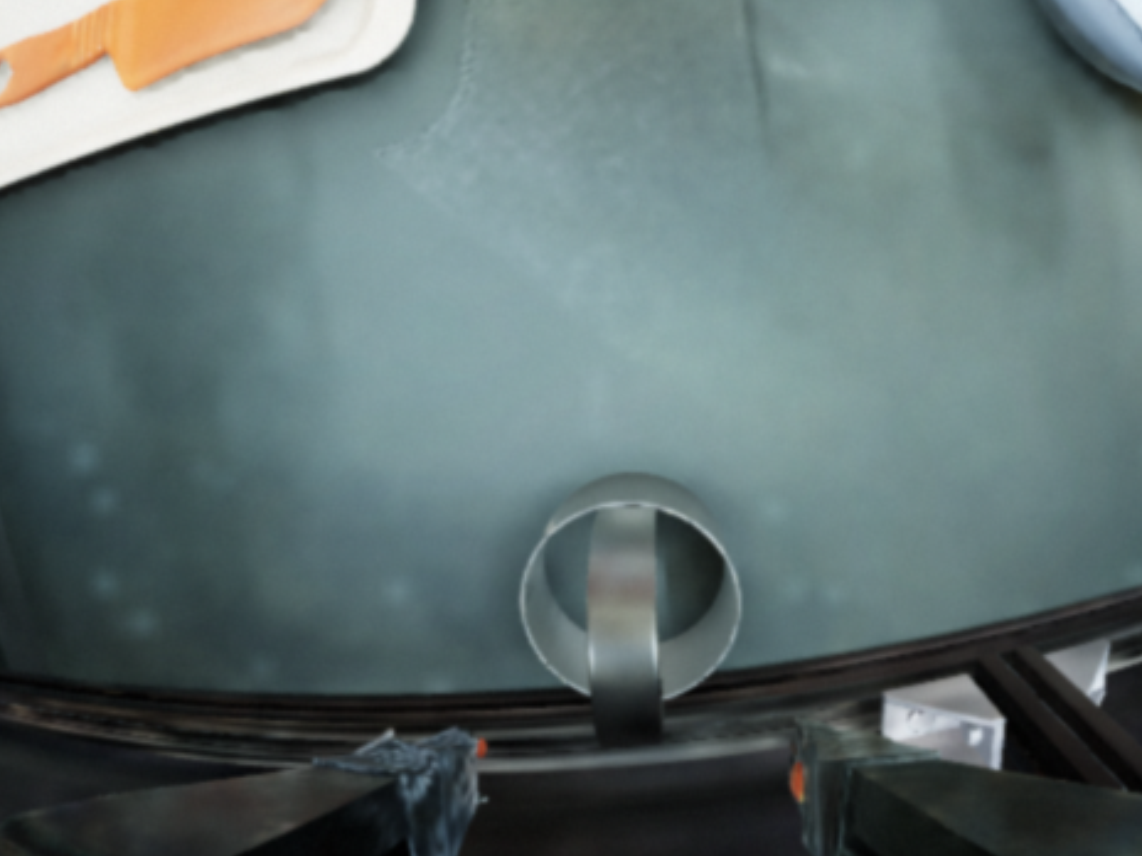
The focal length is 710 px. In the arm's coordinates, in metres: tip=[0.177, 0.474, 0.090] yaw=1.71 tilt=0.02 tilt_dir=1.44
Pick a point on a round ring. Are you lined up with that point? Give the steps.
Round ring: at (623, 515)
Where the gripper would land: (638, 675)
Error right in the image ≈ -0.004 m
Error up in the image ≈ 0.023 m
Image right, in the arm's axes = (cos(yaw), sin(yaw)) = (cos(1.71), sin(1.71)) = (-0.139, 0.990)
Image up, in the arm's axes = (-sin(yaw), cos(yaw)) = (-0.990, -0.139)
Move = error right × image right + error up × image up = -0.004 × (-0.139, 0.990) + 0.023 × (-0.990, -0.139) = (-0.022, -0.007) m
New position = tip + move = (0.177, 0.474) + (-0.022, -0.007) = (0.155, 0.467) m
Distance to move = √((-0.022)² + (-0.007)²) = 0.023 m
Lined up (within 0.02 m)? 0.023 ≥ 0.02, so no
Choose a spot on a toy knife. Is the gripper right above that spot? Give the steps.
Toy knife: at (188, 28)
Where the gripper would land: (638, 675)
Error right in the image ≈ -0.150 m
Error up in the image ≈ 0.169 m
Image right, in the arm's axes = (cos(yaw), sin(yaw)) = (cos(1.71), sin(1.71)) = (-0.139, 0.990)
Image up, in the arm's axes = (-sin(yaw), cos(yaw)) = (-0.990, -0.139)
Move = error right × image right + error up × image up = -0.150 × (-0.139, 0.990) + 0.169 × (-0.990, -0.139) = (-0.146, -0.172) m
New position = tip + move = (0.177, 0.474) + (-0.146, -0.172) = (0.031, 0.302) m
Distance to move = √((-0.146)² + (-0.172)²) = 0.226 m
Lined up (within 0.02 m)? 0.226 ≥ 0.02, so no
